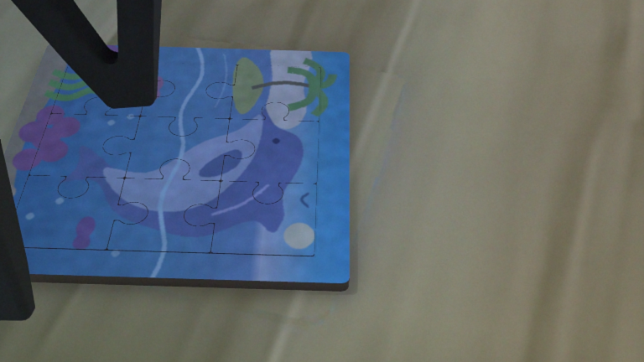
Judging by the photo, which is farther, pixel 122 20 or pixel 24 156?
pixel 24 156

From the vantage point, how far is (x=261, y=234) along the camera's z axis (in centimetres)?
36.9

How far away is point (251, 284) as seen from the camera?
0.35 meters

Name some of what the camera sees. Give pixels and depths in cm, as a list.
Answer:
- blue dolphin puzzle board (64, 262): 35.7 cm

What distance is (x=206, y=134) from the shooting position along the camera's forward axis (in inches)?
16.21

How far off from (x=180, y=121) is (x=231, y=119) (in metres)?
0.02

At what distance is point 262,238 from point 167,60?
0.13 m

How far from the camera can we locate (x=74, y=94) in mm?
430

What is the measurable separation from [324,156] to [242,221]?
0.169 feet

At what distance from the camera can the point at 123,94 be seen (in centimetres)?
25.7

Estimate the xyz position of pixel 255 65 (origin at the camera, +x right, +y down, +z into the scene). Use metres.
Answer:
(-0.032, -0.055, 0.449)

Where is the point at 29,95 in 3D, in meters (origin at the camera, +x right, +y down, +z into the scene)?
(-0.133, -0.039, 0.429)

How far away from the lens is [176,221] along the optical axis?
0.37 m

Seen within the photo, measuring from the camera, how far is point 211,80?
440 millimetres

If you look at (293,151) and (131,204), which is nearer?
(131,204)

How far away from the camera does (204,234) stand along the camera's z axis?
0.37m

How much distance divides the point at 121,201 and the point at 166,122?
0.168 ft

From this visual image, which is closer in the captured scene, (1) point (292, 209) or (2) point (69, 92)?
(1) point (292, 209)
